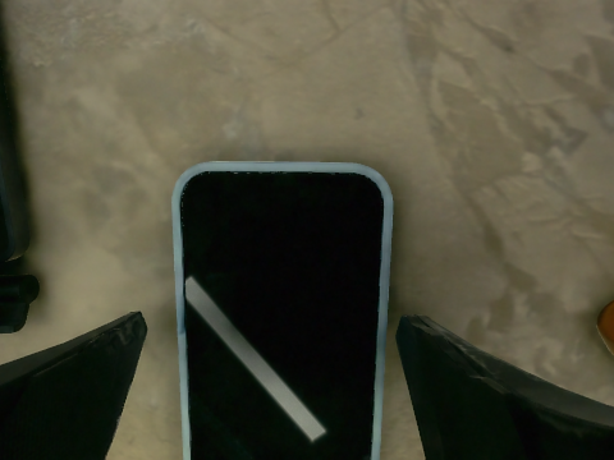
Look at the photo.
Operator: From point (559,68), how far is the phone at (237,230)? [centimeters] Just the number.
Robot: 12.4
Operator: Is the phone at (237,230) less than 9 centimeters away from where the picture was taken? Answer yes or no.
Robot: no
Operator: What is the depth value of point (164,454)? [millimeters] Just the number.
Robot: 171
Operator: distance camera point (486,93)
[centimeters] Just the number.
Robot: 14.5
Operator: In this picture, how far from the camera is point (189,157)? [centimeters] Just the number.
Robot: 15.1
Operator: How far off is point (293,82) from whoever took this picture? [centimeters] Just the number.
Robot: 14.6
